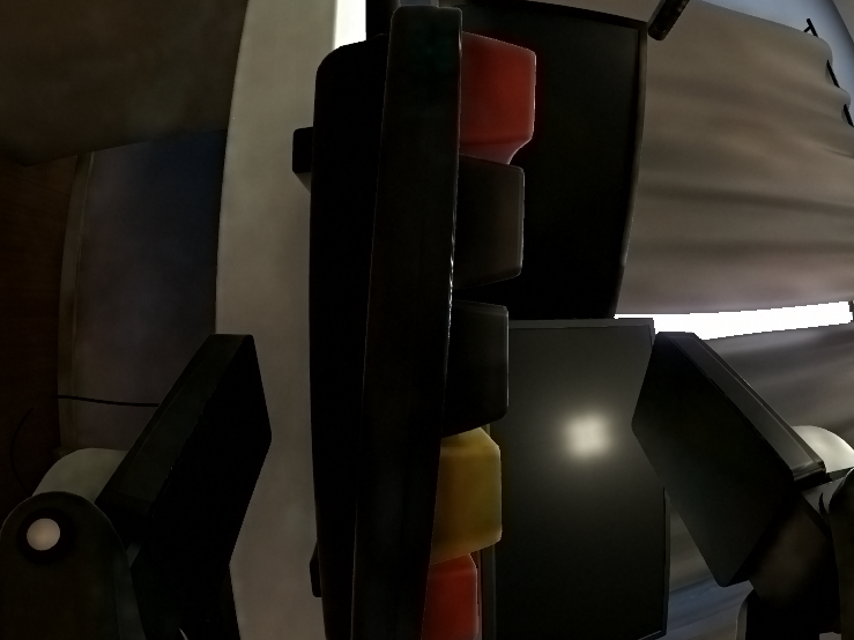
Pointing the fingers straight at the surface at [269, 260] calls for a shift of 0.047 m to the left and 0.001 m up.
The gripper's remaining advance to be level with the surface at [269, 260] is 0.054 m.
